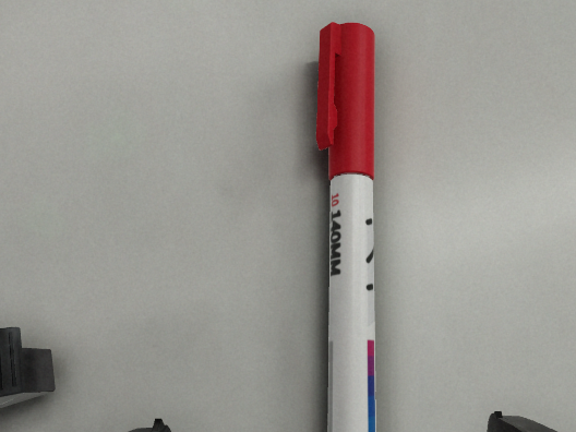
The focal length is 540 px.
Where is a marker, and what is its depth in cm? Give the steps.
Location: (354, 150)
Opposite edges: (317, 100), (375, 101)
Size in the image = √((375 − 317)² + (101 − 100)²) = 58 px
Actual size ≈ 1.4 cm
Distance = focal length × actual size / size in the image = 540 × 1.4 / 58 = 13.0 cm
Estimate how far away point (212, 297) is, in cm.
12.7
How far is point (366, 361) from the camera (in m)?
0.112
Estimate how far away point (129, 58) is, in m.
0.147
